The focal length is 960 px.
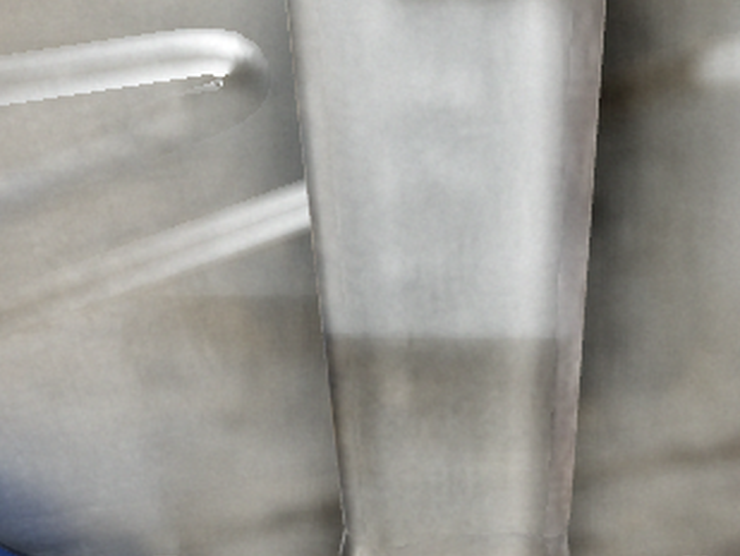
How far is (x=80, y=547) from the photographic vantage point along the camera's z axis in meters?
0.141

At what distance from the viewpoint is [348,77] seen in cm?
8.7

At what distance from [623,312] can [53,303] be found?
6.9 cm

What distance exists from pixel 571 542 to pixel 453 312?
53 millimetres

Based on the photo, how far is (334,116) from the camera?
0.291ft

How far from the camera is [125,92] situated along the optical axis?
107 millimetres

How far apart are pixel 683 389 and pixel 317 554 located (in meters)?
0.058

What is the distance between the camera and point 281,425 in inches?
4.99

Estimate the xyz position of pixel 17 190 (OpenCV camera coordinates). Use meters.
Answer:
(-0.040, -0.010, 0.116)

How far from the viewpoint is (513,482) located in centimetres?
10.8

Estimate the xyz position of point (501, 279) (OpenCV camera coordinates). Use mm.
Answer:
(13, 0, 95)

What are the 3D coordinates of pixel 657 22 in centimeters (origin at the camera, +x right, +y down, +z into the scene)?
(3.0, -2.7, 9.9)

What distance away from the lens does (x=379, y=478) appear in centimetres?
10.9

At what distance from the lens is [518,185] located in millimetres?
90

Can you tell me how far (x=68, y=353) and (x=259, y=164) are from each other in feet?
0.118

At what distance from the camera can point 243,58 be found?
0.346 feet
